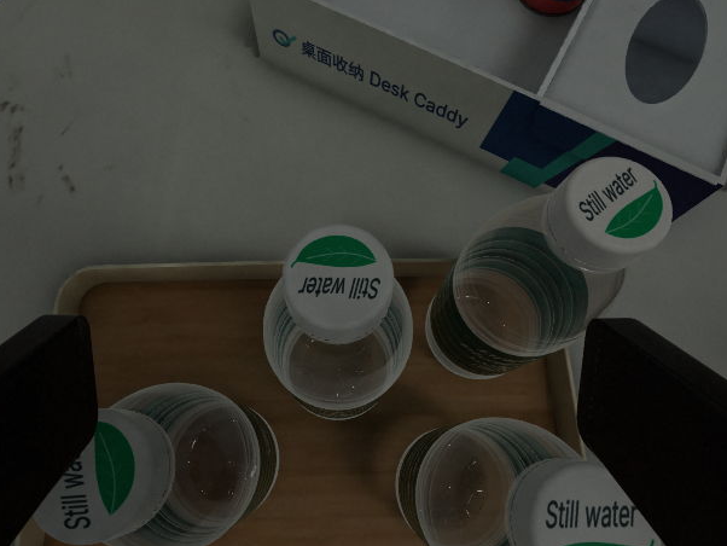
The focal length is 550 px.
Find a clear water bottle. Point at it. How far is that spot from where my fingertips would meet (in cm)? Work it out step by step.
Where the fingertips would meet: at (338, 344), depth: about 10.6 cm
Clear water bottle: at (496, 288), depth: about 20.2 cm
Ahead = object depth - fingertip depth = 20.2 - 10.6 = 9.6 cm
Right of the fingertips: about 5.9 cm
Down from the fingertips: about -0.4 cm
Straight-line distance = sqrt(ahead^2 + right^2 + down^2) = sqrt(9.6^2 + 5.9^2 + (-0.4)^2) = 11.3 cm
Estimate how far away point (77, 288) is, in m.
0.34
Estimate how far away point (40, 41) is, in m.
0.42
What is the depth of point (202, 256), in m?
0.36
